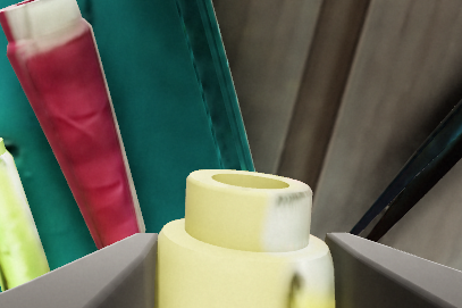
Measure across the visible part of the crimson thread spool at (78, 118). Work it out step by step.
True size: about 1.4 cm
Endpoints: (44, 131), (113, 105)
Size in the image = sqrt((113 - 44)^2 + (131 - 105)^2) = 74 px
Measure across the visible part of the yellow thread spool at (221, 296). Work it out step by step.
True size: about 1.9 cm
Endpoints: (154, 296), (334, 296)
Size in the image = 334 - 154 = 180 px
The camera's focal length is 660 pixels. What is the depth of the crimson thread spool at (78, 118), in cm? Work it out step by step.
Distance = focal length * true size / size in the image = 660 * 1.4 / 74 = 12.5 cm
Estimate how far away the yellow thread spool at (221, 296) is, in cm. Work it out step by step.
Distance = focal length * true size / size in the image = 660 * 1.9 / 180 = 7.0 cm
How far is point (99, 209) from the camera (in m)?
0.131
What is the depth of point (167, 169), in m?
0.144
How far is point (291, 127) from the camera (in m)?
0.152
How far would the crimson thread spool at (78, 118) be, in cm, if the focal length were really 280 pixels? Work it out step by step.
Distance = focal length * true size / size in the image = 280 * 1.4 / 74 = 5.3 cm
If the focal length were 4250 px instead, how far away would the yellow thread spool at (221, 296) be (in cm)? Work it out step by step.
Distance = focal length * true size / size in the image = 4250 * 1.9 / 180 = 44.9 cm
